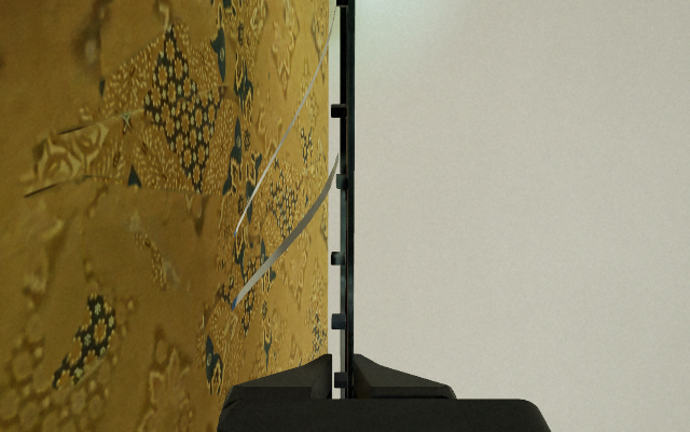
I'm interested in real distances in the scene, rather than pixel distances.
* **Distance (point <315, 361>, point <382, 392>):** 55 mm
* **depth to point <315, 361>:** 193 mm
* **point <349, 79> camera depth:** 165 mm
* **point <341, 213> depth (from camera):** 195 mm
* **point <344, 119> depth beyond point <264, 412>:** 51 mm
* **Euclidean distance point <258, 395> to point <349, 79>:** 82 mm
